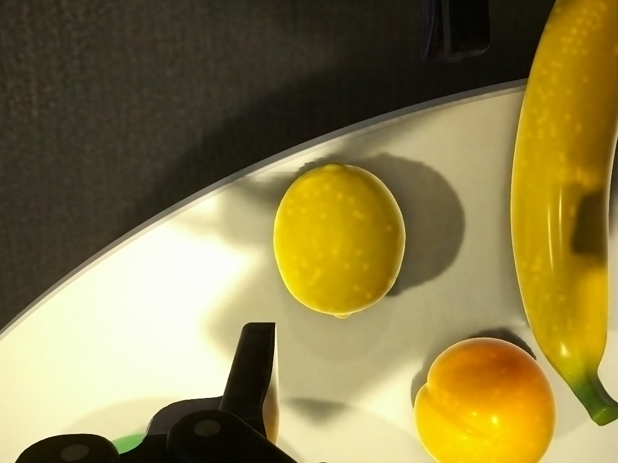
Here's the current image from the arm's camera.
Depth check: is the spot at x=148, y=93 in front of the toy lemon seen at x=326, y=234 from the camera's point of view? Answer yes or no.
no
Identify the one closer to the camera: the spot at x=75, y=264 or the spot at x=286, y=284.
the spot at x=286, y=284
Measure how far the yellow orange toy fruit seen at x=478, y=402 and the yellow toy banana seen at x=565, y=114 are from each other. (Unit: millimeters)
118 mm
What's the camera's distance to the yellow orange toy fruit seen at x=478, y=402, in millimeters?
298 mm
What's the range from the camera to the spot at x=136, y=29, in millimeters?
1020 mm
Depth estimate for the yellow toy banana seen at x=565, y=114, please. (Unit: millimeters)
275 mm
What distance is there between the spot at x=533, y=225 and the toy lemon seen at x=326, y=234, in millimeters?
84 mm
Taking 200 mm as the threshold, is the spot at x=456, y=361 beyond it from the camera? Answer yes or no.
yes
